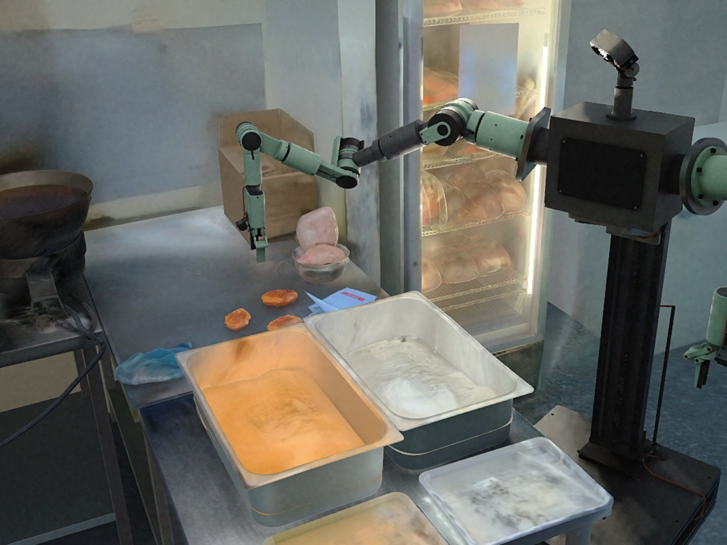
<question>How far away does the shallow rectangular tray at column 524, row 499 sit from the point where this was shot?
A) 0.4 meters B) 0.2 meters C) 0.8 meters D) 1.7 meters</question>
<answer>D</answer>
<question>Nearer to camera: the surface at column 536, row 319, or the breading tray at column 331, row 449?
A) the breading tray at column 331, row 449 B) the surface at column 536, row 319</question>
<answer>A</answer>
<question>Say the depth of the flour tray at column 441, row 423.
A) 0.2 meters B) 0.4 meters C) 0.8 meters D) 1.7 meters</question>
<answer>D</answer>
